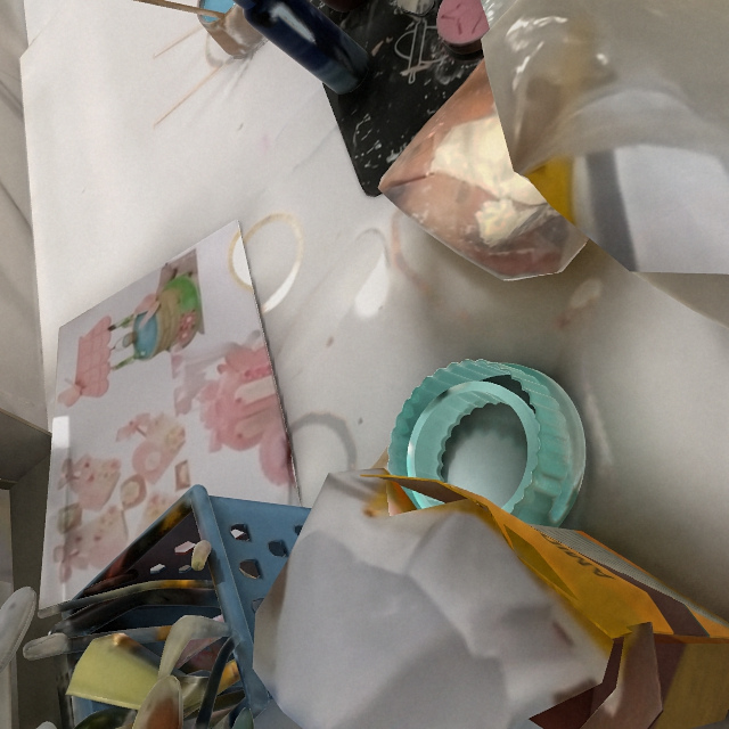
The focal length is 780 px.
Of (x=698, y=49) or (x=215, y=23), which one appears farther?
(x=215, y=23)

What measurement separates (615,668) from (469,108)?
0.291 meters

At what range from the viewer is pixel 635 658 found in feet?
0.569

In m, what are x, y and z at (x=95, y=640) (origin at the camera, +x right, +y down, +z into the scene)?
(-0.104, 0.107, 0.302)

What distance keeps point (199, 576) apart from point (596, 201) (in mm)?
317

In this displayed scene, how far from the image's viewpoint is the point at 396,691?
0.179m

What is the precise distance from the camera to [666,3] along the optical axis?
18.8 cm

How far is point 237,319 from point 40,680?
257mm

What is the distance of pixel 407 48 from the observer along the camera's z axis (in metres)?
0.483

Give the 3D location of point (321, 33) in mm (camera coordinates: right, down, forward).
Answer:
(-25, -195, 460)

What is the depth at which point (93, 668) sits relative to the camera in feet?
0.970

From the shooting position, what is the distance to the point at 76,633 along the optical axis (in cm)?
36.6

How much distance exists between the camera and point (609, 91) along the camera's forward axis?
173 millimetres

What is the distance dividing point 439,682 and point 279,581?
0.054 meters

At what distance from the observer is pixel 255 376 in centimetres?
47.9

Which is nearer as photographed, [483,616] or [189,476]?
[483,616]

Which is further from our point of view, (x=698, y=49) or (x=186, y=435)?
(x=186, y=435)

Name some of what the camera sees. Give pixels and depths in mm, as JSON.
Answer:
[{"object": "blue bottle", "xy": [346, 60], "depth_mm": 479}]
